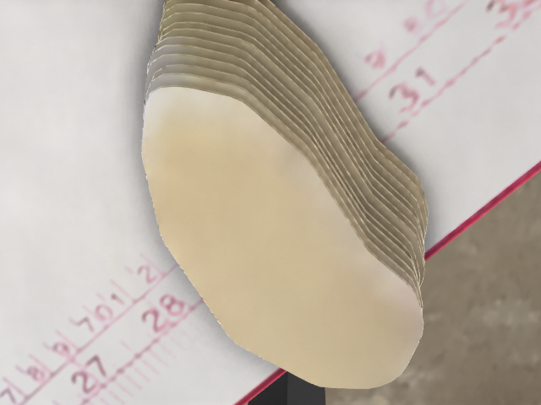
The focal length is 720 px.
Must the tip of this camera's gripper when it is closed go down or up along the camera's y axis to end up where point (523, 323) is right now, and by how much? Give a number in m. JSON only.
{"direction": "down", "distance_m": 0.153}

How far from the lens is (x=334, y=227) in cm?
14.2

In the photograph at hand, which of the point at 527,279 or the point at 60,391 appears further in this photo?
the point at 527,279

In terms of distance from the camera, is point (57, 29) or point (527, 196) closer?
point (57, 29)

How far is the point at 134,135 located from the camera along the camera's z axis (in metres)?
0.156

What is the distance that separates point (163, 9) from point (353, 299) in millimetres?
70

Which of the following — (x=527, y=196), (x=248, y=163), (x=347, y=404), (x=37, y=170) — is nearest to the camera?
(x=248, y=163)

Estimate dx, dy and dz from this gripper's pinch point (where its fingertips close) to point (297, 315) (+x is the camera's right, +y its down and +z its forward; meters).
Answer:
(0.007, 0.000, 0.053)

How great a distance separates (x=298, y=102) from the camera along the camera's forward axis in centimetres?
14.0

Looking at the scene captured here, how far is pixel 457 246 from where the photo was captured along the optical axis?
1009 millimetres

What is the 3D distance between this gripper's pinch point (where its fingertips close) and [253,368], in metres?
0.081

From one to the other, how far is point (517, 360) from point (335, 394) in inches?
10.86

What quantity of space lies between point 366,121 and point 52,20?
6.9 centimetres

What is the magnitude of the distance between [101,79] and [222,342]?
0.221ft

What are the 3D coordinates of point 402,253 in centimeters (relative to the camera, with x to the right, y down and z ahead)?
(2.7, 1.0, 14.7)

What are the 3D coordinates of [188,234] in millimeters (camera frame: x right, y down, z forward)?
(-16, 6, 143)

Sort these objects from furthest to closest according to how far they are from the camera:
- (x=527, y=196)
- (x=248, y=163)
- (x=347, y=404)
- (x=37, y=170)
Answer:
(x=347, y=404), (x=527, y=196), (x=37, y=170), (x=248, y=163)

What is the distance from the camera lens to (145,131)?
13.6 centimetres

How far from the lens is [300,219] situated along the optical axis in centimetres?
14.1

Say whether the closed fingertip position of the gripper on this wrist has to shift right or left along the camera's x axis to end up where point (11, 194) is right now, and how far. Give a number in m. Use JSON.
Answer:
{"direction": "left", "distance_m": 0.057}

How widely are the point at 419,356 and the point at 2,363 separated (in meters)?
0.959

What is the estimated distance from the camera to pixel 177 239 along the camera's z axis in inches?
5.66

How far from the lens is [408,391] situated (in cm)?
109.3

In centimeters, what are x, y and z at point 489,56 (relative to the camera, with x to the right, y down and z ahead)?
(4.5, -3.0, 14.7)

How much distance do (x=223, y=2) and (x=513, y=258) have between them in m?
0.947

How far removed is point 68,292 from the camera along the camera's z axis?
169 mm

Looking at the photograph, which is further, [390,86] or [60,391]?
[60,391]
